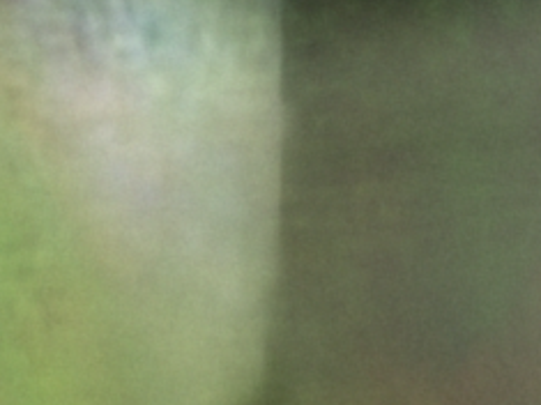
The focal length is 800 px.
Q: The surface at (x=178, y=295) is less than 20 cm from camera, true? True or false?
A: True.
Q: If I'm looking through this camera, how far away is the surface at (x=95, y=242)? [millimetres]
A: 110 mm.
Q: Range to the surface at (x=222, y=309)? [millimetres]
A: 103 mm.
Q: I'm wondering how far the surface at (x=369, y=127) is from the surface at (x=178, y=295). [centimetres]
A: 3.3 cm.
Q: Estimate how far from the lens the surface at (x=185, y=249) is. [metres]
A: 0.105 m.
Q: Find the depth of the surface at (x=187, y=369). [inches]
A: 4.2 in.
